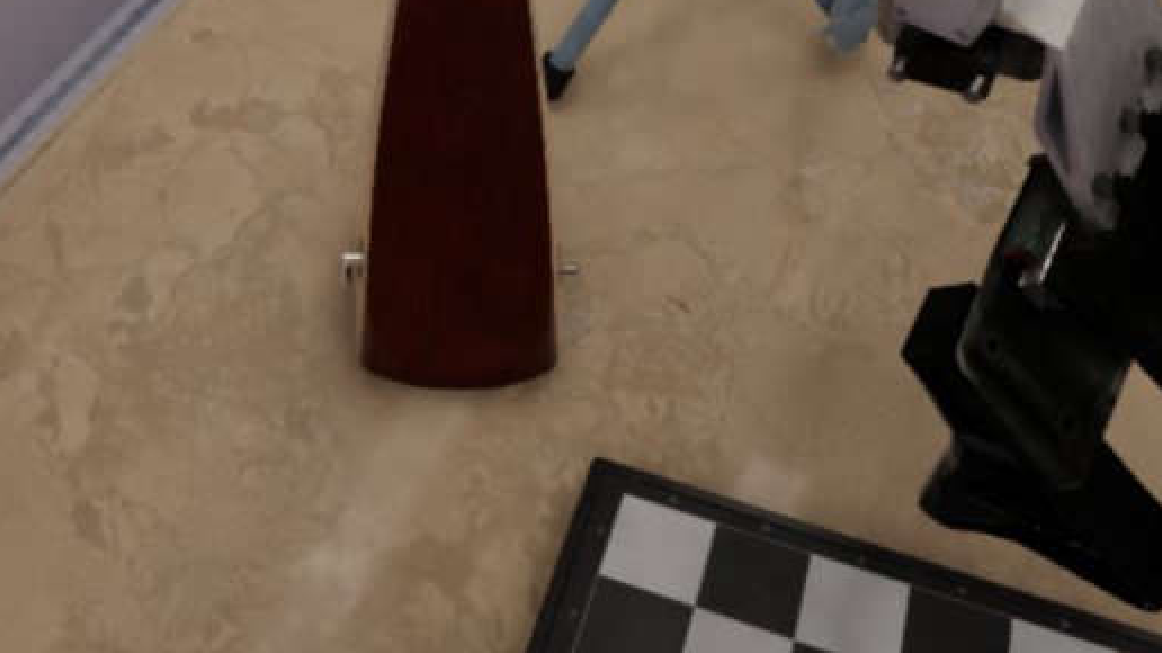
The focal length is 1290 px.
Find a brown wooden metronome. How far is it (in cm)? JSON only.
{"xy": [449, 16], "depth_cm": 44.5}
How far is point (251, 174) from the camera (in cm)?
63.7
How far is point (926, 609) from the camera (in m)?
0.459
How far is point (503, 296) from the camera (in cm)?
51.8
